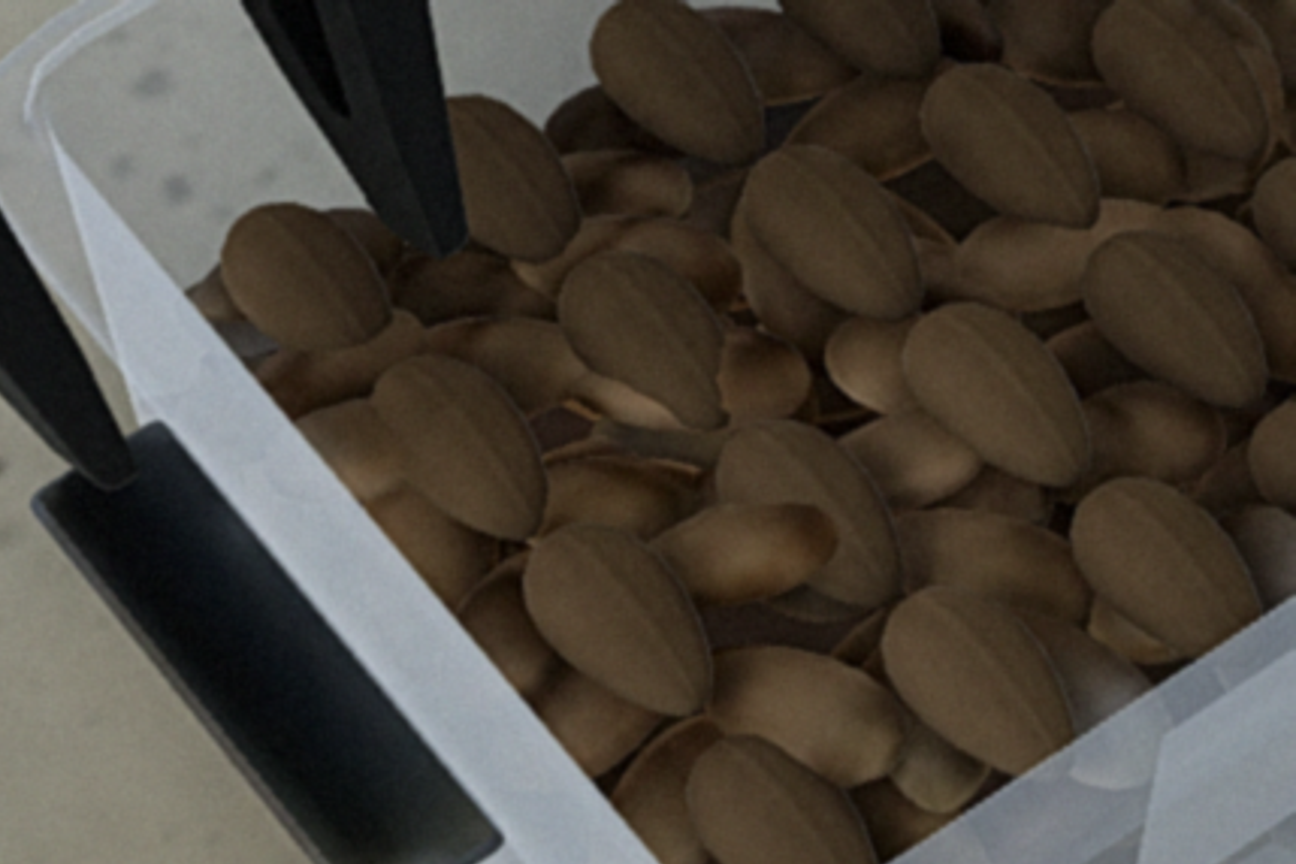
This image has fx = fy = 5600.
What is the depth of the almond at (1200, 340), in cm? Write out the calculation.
Physical size ~ 2.3 cm
Endpoints: (1101, 241), (1259, 399)
Size in pixels = sqrt((1259 - 1101)**2 + (399 - 241)**2) = 223 px
Depth = focal length * physical size / size in pixels = 5600 * 2.3 / 223 = 57.8 cm
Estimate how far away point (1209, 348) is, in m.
0.56
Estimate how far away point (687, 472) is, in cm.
55.4
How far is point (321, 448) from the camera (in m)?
0.55
